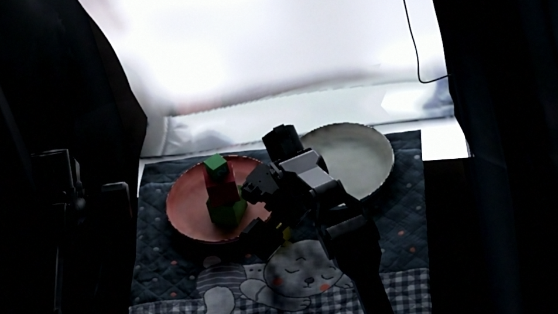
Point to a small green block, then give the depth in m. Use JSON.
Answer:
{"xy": [221, 170], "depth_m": 4.405}

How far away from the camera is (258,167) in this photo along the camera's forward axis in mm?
4344

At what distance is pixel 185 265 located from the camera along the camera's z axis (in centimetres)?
444.0

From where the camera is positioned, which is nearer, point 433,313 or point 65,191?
point 65,191

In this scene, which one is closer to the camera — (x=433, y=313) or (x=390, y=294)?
(x=390, y=294)

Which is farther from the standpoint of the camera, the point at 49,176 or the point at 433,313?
the point at 433,313

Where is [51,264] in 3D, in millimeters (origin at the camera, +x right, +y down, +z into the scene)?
(-335, 158, 3890)

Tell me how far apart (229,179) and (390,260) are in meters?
0.30

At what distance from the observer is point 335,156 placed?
454.0cm

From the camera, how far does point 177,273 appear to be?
4.43 metres

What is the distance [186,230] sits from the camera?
448.0 centimetres

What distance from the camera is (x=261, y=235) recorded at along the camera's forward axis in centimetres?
430.8

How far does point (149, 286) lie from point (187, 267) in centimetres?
7.2

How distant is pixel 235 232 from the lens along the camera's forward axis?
446.2 cm

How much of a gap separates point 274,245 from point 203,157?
13.88 inches

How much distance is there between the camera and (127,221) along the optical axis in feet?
13.50

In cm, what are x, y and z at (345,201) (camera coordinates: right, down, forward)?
(10.1, 6.8, 402.1)

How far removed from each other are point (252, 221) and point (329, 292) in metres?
0.17
